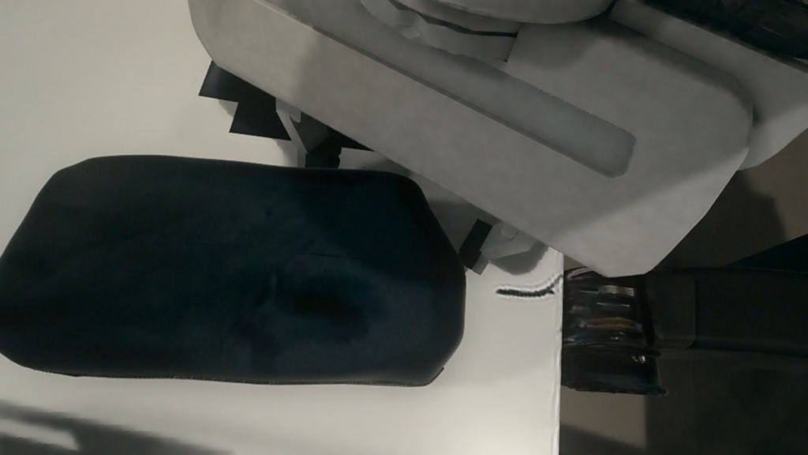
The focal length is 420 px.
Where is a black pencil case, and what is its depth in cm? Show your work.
Location: (172, 297)
Edges: (228, 382), (238, 161)
Apparent span = sqrt((238 - 228)^2 + (382 - 161)^2) = 221 px
Actual span ≈ 9.2 cm
Depth = focal length * actual span / apparent span = 420 * 9.2 / 221 = 17.5 cm
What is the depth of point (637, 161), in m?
0.122
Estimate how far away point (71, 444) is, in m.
0.192
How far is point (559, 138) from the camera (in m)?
0.132
